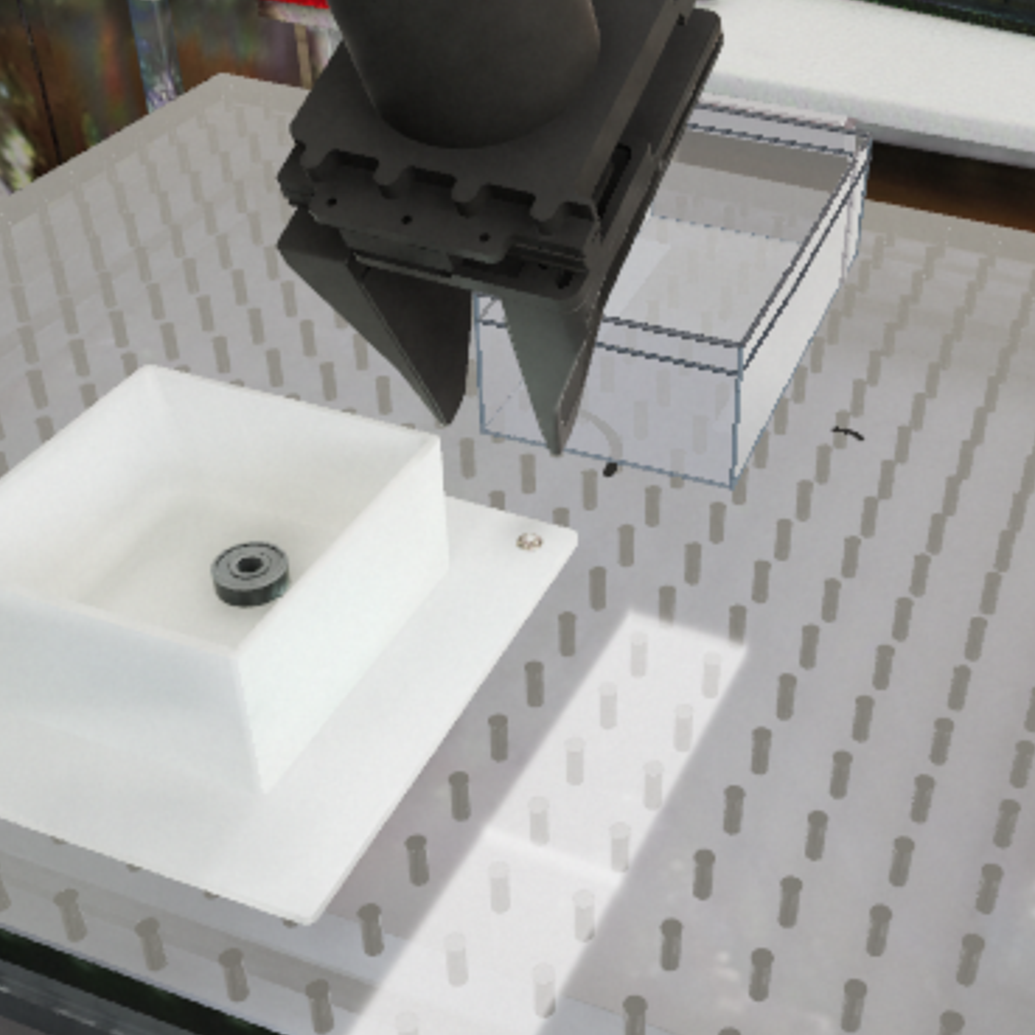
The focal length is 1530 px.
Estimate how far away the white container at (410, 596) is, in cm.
44.9
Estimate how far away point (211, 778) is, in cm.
42.7
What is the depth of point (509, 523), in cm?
52.5
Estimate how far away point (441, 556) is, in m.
0.497
